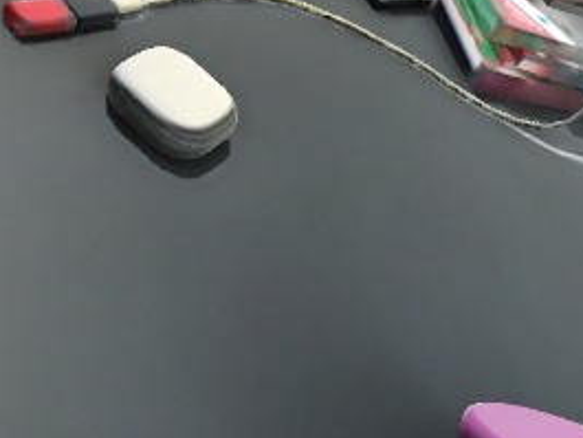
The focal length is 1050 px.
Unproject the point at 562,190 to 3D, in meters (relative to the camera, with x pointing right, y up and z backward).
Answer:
(0.174, 0.018, -0.686)

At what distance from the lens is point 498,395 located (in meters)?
0.516

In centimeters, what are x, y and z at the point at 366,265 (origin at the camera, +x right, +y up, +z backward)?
(3.7, -2.3, -52.7)

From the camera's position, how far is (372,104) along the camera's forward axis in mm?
631

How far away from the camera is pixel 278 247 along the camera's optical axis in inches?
19.68

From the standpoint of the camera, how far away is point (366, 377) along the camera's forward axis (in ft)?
1.554

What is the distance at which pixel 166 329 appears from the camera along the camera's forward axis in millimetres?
429

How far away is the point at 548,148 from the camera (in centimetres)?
71.4

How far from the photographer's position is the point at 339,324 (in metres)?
0.487

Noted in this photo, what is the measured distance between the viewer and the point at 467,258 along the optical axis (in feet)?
1.897

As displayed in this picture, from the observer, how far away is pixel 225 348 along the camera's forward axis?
43.9cm

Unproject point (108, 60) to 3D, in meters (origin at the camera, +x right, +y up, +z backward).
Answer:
(-0.092, 0.079, -0.524)
